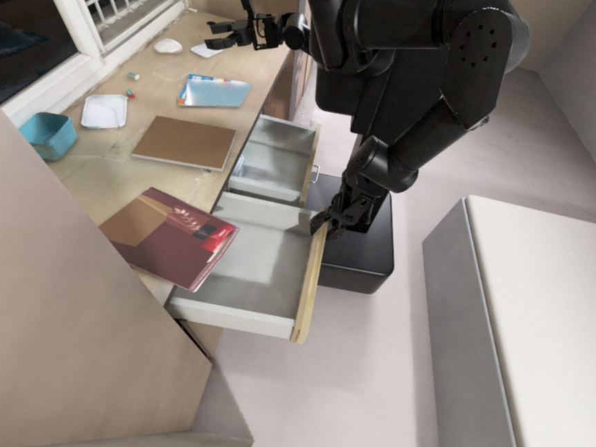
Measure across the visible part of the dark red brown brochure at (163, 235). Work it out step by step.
Actual size: about 30.9 cm
Endpoints: (115, 213), (217, 261)
Size in the image = sqrt((217 - 115)^2 + (261 - 213)^2) = 113 px
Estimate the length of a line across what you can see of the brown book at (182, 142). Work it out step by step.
Actual size: about 27.7 cm
Endpoints: (142, 135), (229, 151)
Size in the image = sqrt((229 - 142)^2 + (151 - 135)^2) = 88 px
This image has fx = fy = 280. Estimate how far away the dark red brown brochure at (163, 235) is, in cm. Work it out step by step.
Distance from the camera = focal length * actual size / size in the image = 280 * 30.9 / 113 = 76.6 cm
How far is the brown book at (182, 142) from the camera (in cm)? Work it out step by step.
Distance from the camera = focal length * actual size / size in the image = 280 * 27.7 / 88 = 88.1 cm
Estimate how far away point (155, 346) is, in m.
0.618
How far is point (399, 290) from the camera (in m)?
1.584
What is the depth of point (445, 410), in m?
1.206
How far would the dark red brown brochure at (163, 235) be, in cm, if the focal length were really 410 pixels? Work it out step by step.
Distance from the camera = focal length * actual size / size in the image = 410 * 30.9 / 113 = 112.1 cm
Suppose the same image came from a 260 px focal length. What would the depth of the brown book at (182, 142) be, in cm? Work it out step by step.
Distance from the camera = focal length * actual size / size in the image = 260 * 27.7 / 88 = 81.8 cm
